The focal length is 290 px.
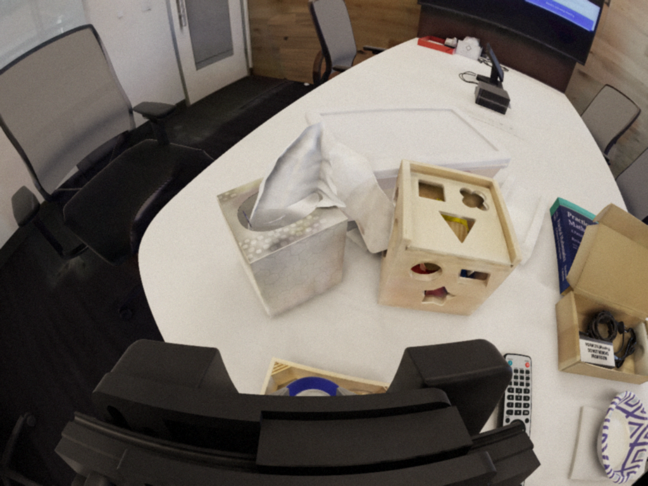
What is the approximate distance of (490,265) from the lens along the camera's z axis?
270 mm

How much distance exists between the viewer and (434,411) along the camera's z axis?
3.5 cm

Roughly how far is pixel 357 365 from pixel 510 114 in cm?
106.1

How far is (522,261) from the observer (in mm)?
415

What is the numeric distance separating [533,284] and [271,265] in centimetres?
42.9

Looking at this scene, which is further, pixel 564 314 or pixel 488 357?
pixel 564 314

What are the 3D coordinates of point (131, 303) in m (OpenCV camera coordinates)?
(-0.928, 0.292, 1.142)

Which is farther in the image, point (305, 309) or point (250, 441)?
point (305, 309)

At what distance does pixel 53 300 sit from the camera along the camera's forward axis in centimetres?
109.5

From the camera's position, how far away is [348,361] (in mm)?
328

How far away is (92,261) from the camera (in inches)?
50.33

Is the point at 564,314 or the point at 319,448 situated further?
the point at 564,314

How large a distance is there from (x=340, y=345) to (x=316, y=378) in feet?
0.59

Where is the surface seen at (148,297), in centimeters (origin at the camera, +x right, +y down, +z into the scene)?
(-26.5, 8.3, 36.9)

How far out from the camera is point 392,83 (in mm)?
908

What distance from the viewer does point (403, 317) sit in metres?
0.36

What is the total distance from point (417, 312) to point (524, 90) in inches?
60.88
